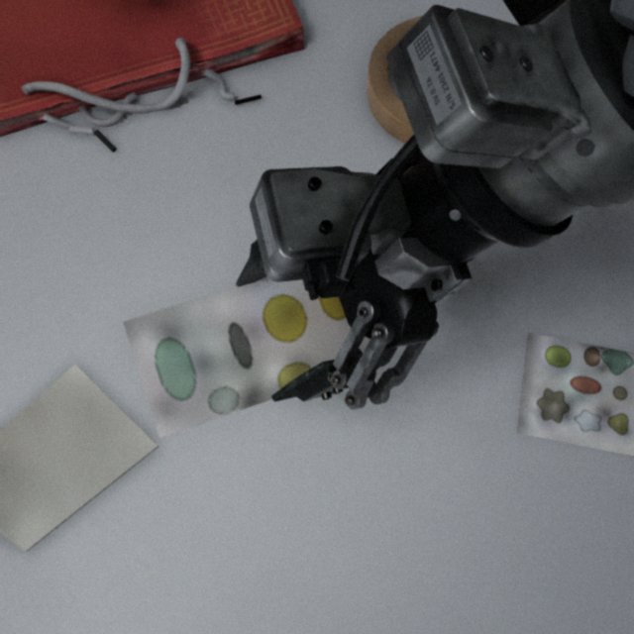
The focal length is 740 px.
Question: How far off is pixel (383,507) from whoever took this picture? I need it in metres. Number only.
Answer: 0.469

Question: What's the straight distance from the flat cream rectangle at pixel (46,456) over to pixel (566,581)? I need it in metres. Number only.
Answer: 0.335

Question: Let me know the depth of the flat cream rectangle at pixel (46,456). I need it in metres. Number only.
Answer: 0.462

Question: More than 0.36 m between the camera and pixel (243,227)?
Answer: yes

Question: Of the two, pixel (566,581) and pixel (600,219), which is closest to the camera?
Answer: pixel (566,581)

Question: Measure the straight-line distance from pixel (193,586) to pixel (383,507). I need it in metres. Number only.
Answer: 0.127

